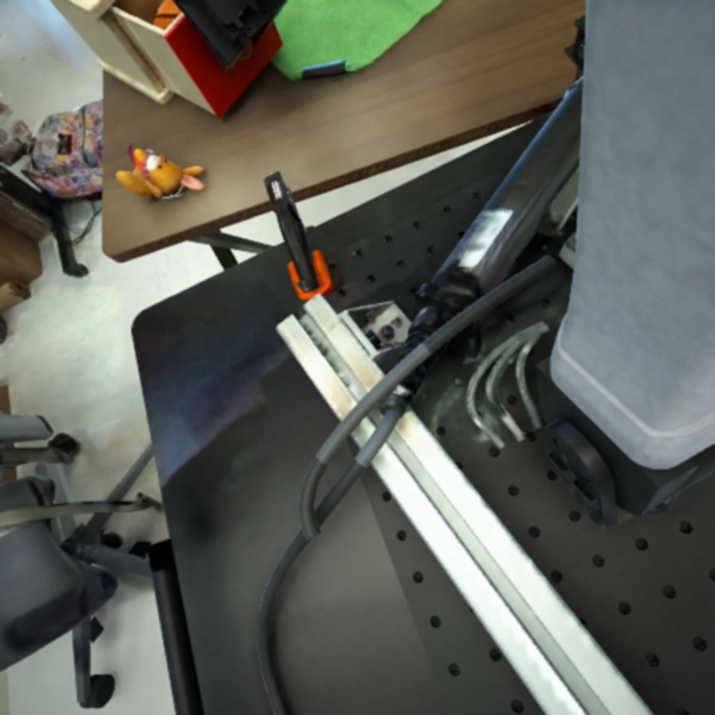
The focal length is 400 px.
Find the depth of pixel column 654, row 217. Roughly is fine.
3 inches
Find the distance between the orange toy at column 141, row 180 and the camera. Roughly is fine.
17 inches
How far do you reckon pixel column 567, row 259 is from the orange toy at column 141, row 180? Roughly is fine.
17 inches
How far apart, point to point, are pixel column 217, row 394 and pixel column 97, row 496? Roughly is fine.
45 inches
